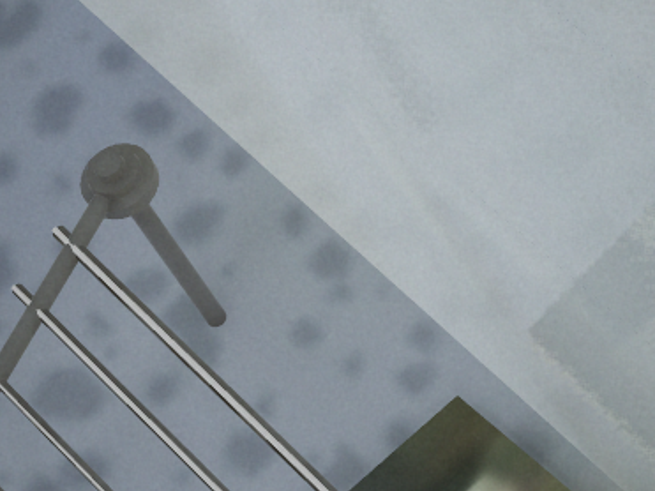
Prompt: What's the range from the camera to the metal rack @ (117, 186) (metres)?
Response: 1.70

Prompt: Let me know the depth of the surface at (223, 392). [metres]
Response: 1.63

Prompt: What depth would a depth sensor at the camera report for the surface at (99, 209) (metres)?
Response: 1.70

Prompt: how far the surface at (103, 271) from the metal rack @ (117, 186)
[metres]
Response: 0.04

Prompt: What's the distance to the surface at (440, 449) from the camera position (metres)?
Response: 1.73

